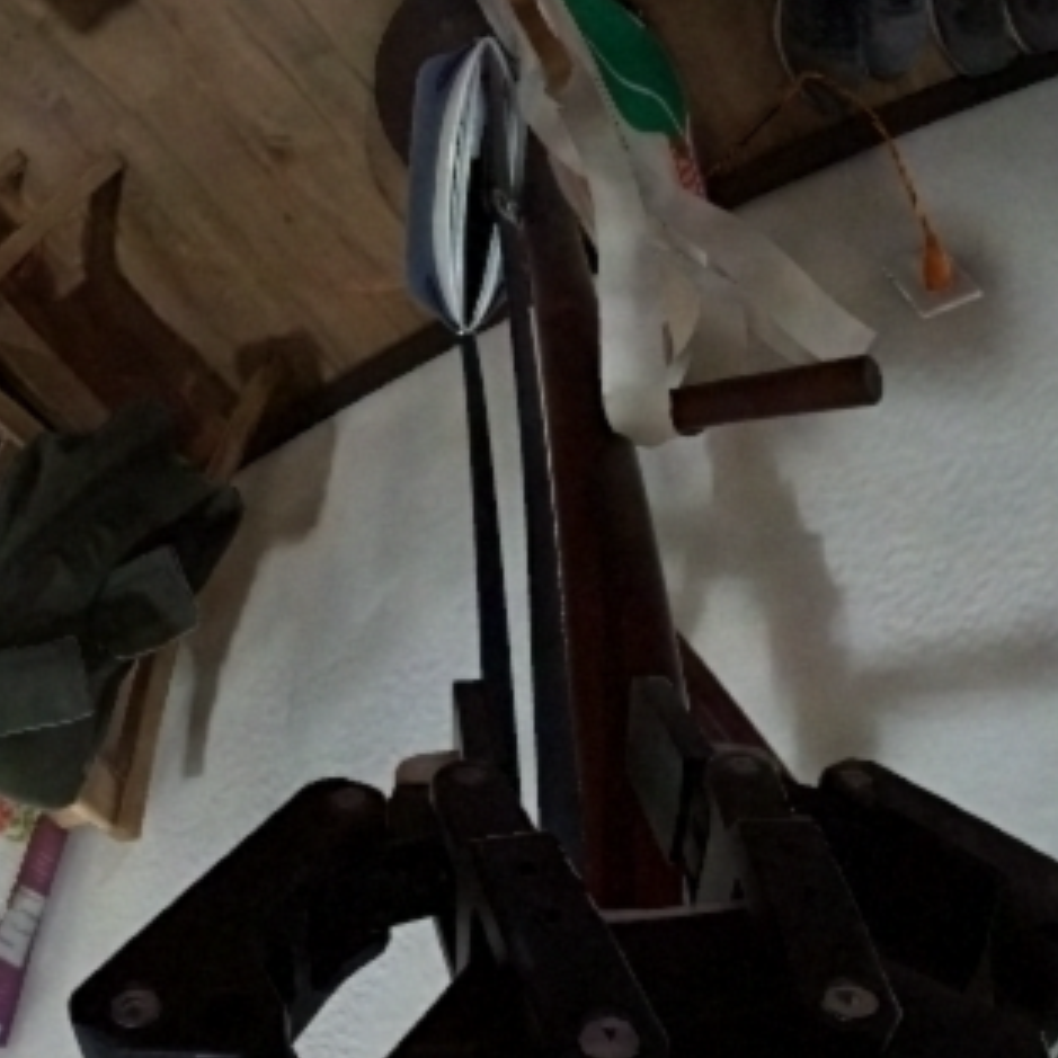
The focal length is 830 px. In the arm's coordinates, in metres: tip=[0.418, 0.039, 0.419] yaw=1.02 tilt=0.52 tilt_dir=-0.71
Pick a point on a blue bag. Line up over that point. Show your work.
Blue bag: pixel (447, 221)
Going straight down, the gripper lands at: (516, 113)
Gap right in the image ≈ -0.043 m
Gap up in the image ≈ -0.066 m
Image right, in the arm's axes = (cos(yaw), sin(yaw)) = (cos(1.02), sin(1.02)) = (0.523, 0.852)
Image up, in the arm's axes = (-sin(yaw), cos(yaw)) = (-0.852, 0.523)
Move = gap right × image right + gap up × image up = -0.043 × (0.523, 0.852) + (-0.066) × (-0.852, 0.523) = (0.034, -0.071) m
Target = tip + move = (0.418, 0.039) + (0.034, -0.071) = (0.452, -0.032) m
Length of the move = √(0.034² + (-0.071)²) = 0.079 m
Lined up already (within 0.02 m)? 0.079 ≥ 0.02, so no
